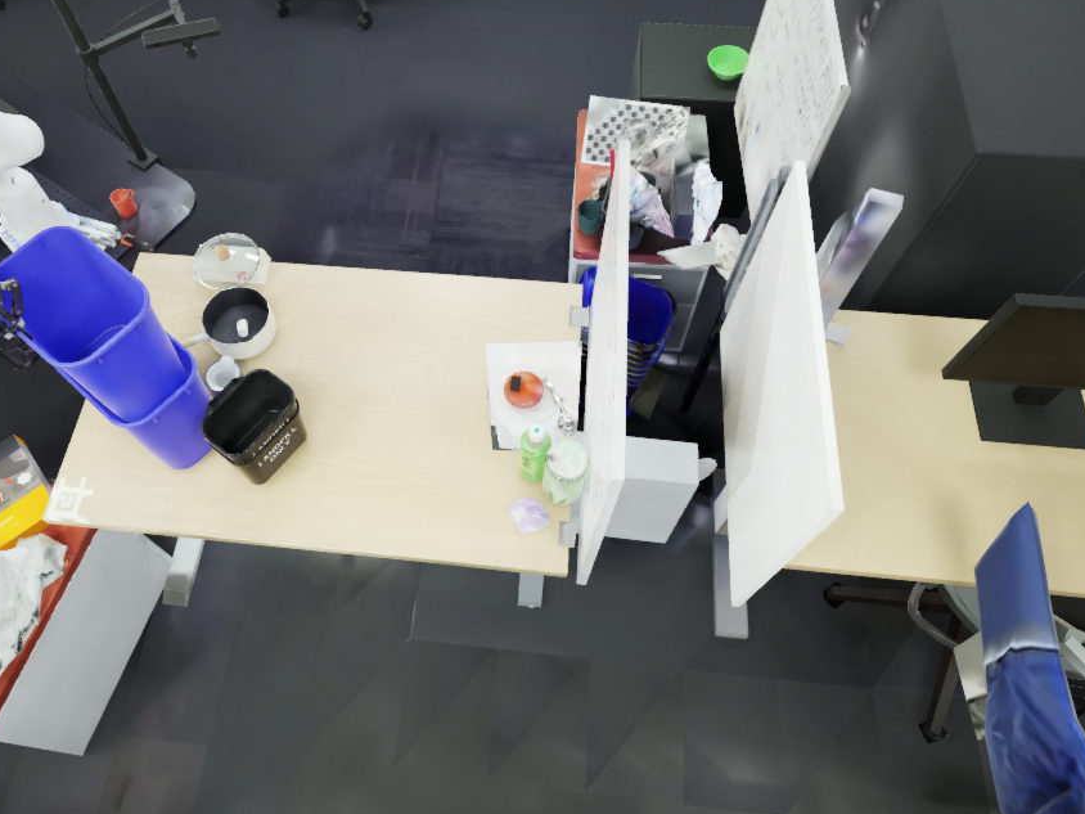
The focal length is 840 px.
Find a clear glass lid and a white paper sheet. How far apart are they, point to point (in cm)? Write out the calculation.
Clear glass lid: at (210, 266), depth: about 209.5 cm
White paper sheet: at (502, 422), depth: about 194.1 cm
Difference in the image plane: about 80.8 cm
Depth difference = 209.5 - 194.1 = 15.4 cm
Straight-line distance = sqrt(difference in the image plane^2 + depth difference^2) = sqrt(80.8^2 + 15.4^2) = 82.3 cm
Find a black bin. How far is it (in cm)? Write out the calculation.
Location: (237, 408)
Opposite edges: (214, 446), (281, 379)
Size in the image = sqrt((281 - 214)^2 + (446 - 379)^2) = 95 px
Real size: about 21.0 cm
Distance = focal length * real size / size in the image = 840 * 21.0 / 95 = 185.7 cm
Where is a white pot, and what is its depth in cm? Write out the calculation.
Location: (264, 323)
Opposite edges: (204, 306), (263, 351)
Size in the image = sqrt((263 - 204)^2 + (351 - 306)^2) = 74 px
Real size: about 17.8 cm
Distance = focal length * real size / size in the image = 840 * 17.8 / 74 = 202.1 cm
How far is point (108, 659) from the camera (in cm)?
231.0
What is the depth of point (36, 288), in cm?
158.7
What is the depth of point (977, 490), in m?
1.82
